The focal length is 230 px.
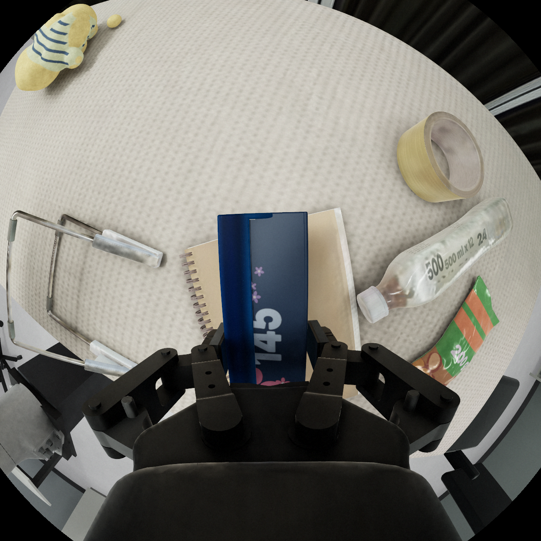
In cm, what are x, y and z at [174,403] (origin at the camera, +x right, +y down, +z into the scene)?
(-4.7, 6.5, 9.4)

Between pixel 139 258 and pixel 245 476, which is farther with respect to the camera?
pixel 139 258

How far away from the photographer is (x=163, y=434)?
51 millimetres

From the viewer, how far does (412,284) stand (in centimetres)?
17.3

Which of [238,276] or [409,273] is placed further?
[409,273]

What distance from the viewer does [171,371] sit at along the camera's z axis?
0.319ft

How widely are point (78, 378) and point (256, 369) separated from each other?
52.2cm

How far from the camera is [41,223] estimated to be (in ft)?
0.425

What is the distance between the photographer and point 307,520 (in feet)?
0.046

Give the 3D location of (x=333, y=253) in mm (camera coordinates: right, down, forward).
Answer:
(56, -15, 202)

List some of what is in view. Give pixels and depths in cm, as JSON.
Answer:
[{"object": "silver folding metal stand", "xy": [107, 241], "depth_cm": 17.0}, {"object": "clear plastic bottle", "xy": [471, 238], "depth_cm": 16.6}, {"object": "blue box", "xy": [252, 256], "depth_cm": 12.0}]

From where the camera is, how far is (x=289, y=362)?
126 millimetres

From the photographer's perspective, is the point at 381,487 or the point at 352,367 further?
the point at 352,367

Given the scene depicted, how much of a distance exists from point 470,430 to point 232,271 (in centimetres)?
125.5

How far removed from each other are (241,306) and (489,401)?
3.859ft

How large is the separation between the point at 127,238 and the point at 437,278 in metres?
0.301

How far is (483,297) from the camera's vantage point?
208 millimetres

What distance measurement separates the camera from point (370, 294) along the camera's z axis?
0.188 metres
